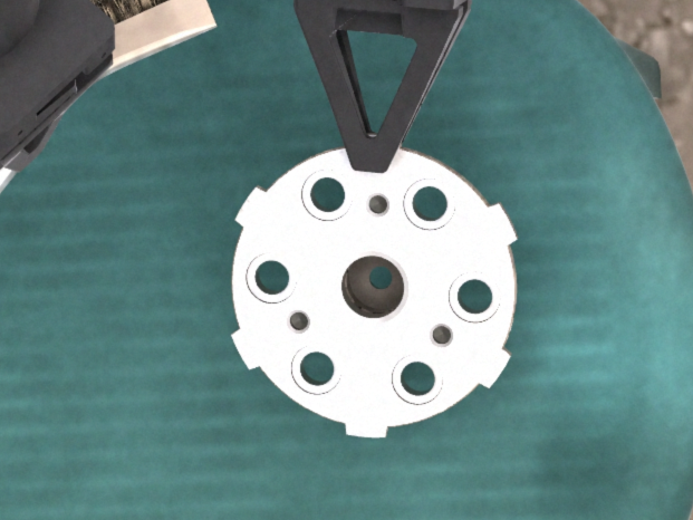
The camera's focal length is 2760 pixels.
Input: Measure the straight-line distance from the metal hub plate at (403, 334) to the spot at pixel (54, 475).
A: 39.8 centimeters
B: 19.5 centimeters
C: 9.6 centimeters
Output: B: 19.5 centimeters
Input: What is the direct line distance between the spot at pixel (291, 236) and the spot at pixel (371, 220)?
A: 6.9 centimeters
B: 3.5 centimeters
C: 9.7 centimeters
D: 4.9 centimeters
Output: B: 3.5 centimeters
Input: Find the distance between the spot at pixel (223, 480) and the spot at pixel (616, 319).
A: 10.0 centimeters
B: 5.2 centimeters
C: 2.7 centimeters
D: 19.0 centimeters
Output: D: 19.0 centimeters
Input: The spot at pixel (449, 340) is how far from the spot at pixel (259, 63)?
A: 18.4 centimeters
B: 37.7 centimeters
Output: A: 18.4 centimeters
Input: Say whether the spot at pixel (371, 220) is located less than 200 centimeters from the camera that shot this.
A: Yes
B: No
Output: A: Yes
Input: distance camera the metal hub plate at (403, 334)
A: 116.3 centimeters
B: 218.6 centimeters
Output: A: 116.3 centimeters
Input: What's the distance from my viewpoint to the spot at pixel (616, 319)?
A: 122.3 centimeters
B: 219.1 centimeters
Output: A: 122.3 centimeters
